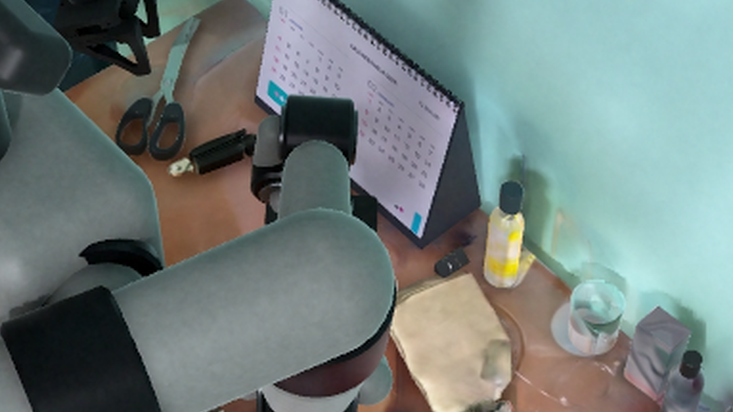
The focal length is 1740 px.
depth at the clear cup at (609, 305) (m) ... 1.63
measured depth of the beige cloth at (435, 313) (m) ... 1.64
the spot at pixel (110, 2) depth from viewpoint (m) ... 1.56
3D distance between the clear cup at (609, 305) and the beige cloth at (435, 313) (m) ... 0.16
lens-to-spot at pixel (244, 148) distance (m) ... 1.76
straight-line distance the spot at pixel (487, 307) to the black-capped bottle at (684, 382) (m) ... 0.22
